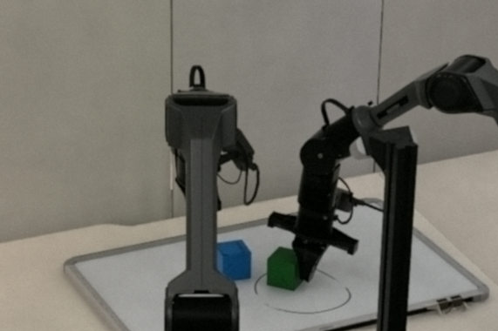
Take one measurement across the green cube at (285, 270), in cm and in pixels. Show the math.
Physical span ≈ 6.9 cm
Edges: (285, 247), (285, 290)
Apparent span = 290 − 247 = 43 px
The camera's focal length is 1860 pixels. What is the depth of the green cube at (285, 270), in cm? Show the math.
Depth = focal length × physical span / apparent span = 1860 × 6.9 / 43 = 298.5 cm
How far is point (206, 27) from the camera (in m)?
3.06
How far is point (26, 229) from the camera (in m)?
3.08
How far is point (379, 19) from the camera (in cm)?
320.2
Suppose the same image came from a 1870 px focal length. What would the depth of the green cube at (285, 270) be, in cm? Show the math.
Depth = focal length × physical span / apparent span = 1870 × 6.9 / 43 = 300.1 cm
